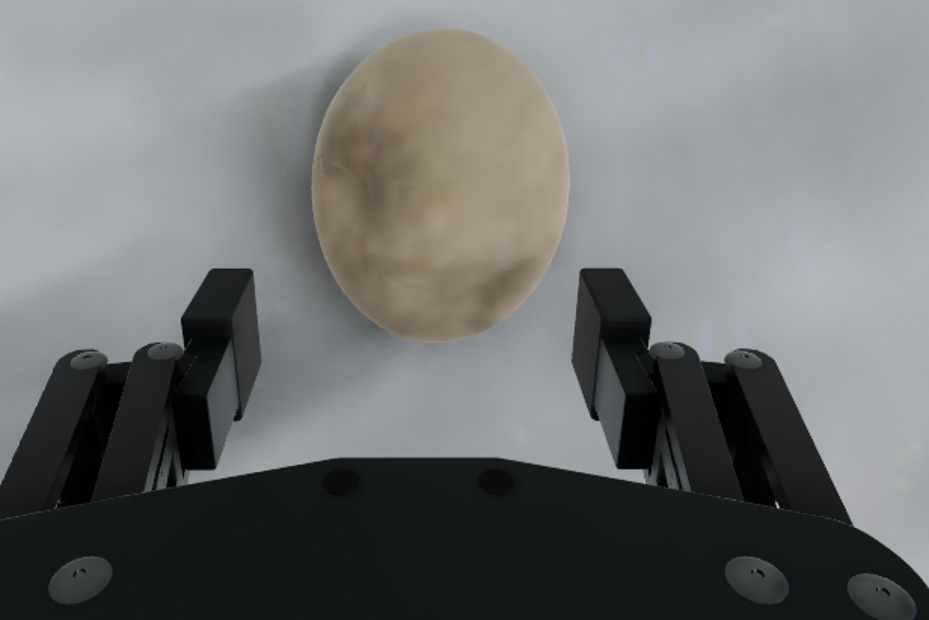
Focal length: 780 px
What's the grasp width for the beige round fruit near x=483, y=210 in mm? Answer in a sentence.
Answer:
The span of the beige round fruit near x=483, y=210 from edge to edge is 50 millimeters.
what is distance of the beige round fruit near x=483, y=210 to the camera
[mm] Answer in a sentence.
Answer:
From the lens, the beige round fruit near x=483, y=210 is about 140 millimeters away.
